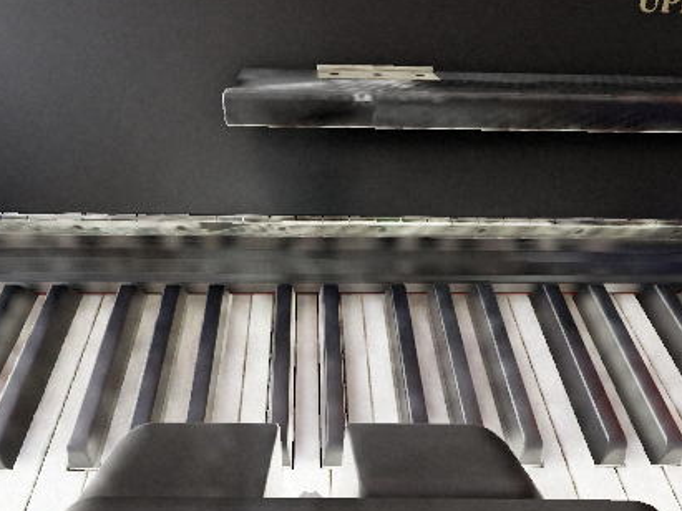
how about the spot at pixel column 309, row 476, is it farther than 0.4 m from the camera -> No.
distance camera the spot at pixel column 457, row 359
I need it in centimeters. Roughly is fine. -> I'd estimate 20 cm.
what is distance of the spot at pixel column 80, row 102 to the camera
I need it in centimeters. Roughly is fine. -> 15 cm, roughly.
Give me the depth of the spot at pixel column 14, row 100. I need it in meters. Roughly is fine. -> Close to 0.14 m.
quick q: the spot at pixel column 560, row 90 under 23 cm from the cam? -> Yes.
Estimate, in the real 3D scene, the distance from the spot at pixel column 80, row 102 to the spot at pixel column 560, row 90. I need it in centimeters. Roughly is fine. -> About 20 cm, straight-line.
